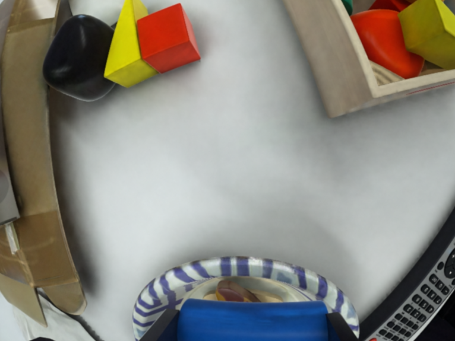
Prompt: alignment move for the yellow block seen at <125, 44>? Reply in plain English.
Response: To line the gripper up with the yellow block seen at <125, 44>, it should move 3 inches to the left and 6 inches up.

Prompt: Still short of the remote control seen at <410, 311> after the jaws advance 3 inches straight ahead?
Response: no

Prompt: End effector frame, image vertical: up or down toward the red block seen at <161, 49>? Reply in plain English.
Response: From the wrist cam's viewpoint, getting the tool on the red block seen at <161, 49> means going up.

